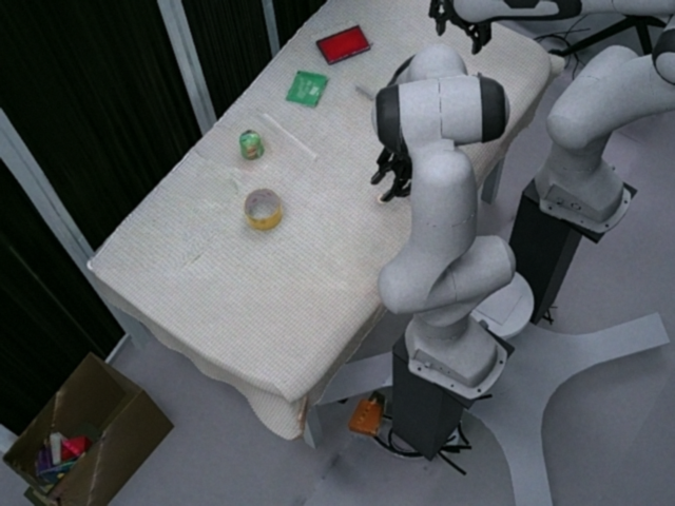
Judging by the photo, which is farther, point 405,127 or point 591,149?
point 591,149

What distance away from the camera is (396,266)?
151.5 centimetres

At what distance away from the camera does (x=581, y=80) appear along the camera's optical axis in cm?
168.9

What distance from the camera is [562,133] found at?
5.463ft

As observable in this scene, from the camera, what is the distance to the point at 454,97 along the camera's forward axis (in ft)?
4.340

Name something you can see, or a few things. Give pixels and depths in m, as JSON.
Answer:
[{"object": "green packet", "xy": [311, 85], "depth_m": 2.192}, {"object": "yellow tape roll", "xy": [256, 193], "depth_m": 2.017}]

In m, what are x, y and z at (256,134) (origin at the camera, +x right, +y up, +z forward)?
(-0.196, 0.288, 2.070)

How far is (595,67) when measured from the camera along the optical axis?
1.697 metres

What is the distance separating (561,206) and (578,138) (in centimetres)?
34.2

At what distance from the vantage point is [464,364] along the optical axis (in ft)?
5.739

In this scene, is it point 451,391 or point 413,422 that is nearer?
point 451,391

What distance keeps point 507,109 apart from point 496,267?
308 millimetres

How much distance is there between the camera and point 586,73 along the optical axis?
1.699m

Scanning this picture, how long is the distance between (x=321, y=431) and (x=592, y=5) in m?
1.432

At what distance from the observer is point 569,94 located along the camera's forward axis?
1.676 meters

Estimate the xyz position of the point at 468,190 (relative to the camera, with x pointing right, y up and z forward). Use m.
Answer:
(0.207, 0.099, 1.347)

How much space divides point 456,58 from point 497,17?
0.207 meters
